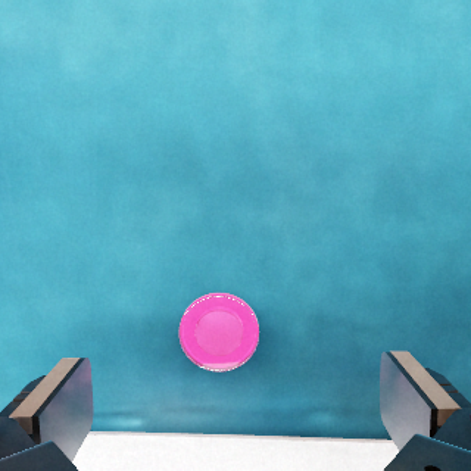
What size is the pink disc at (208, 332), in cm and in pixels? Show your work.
True size: about 2.9 cm
Endpoints: (179, 332), (259, 332)
Size in the image = 259 - 179 = 80 px
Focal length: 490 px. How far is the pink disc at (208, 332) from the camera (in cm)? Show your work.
Distance = focal length * true size / size in the image = 490 * 2.9 / 80 = 17.8 cm
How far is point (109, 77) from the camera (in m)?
0.174
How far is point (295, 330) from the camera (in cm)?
18.7
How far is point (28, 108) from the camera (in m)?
0.176
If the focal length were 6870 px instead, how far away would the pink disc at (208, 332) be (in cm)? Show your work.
Distance = focal length * true size / size in the image = 6870 * 2.9 / 80 = 249.0 cm
